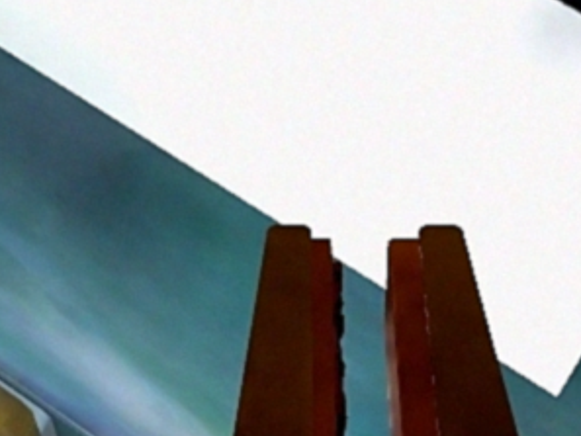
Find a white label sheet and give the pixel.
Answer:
(249, 79)

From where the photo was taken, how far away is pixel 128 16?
21.1cm

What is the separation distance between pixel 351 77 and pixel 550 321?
49mm

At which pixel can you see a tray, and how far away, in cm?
[26, 419], 53.8 cm

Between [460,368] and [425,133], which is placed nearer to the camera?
[460,368]

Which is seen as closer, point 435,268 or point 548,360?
point 435,268

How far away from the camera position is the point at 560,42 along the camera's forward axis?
0.15m

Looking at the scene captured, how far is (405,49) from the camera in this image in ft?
0.56

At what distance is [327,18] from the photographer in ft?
0.58

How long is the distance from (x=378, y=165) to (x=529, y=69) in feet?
0.15

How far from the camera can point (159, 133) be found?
24.1cm

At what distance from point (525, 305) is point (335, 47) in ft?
0.17

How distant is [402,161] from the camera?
19.5 cm

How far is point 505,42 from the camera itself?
0.16 meters

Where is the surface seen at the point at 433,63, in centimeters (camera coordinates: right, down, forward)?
(1.7, -1.8, 17.0)

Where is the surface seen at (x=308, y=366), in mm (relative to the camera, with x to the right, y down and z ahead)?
(2, 13, 128)

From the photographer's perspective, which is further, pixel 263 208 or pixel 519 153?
pixel 263 208

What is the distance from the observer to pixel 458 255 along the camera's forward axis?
14.0 cm
